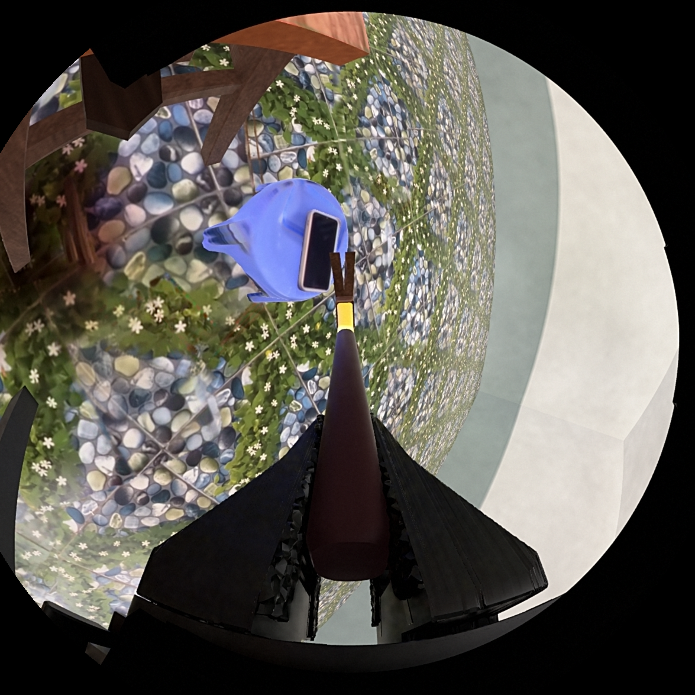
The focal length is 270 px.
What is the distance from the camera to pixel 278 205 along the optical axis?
1.188 ft

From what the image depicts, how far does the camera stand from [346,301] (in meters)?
0.287

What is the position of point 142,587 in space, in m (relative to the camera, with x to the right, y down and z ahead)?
(-0.028, 0.033, 0.019)

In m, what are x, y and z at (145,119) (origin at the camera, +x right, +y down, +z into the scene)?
(-0.149, -0.173, 0.110)

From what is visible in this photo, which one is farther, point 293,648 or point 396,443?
point 396,443

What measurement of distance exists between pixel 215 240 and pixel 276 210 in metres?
0.127

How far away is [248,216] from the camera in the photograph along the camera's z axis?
1.169 ft

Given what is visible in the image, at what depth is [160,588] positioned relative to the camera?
1.9 cm

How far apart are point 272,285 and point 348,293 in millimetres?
157

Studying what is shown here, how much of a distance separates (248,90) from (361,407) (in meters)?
0.317

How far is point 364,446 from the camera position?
64 millimetres

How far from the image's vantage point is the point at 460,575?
0.082ft

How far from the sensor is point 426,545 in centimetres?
3.2

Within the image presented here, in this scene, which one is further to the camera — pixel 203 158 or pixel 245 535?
pixel 203 158

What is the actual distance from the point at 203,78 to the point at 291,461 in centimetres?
30.2

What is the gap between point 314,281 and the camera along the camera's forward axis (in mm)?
447

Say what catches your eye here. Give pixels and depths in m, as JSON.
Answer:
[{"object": "blue plastic stool", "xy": [260, 221], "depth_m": 0.349}, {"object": "black phone", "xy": [327, 238], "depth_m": 0.442}, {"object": "small wooden stool", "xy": [266, 63], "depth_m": 0.136}]
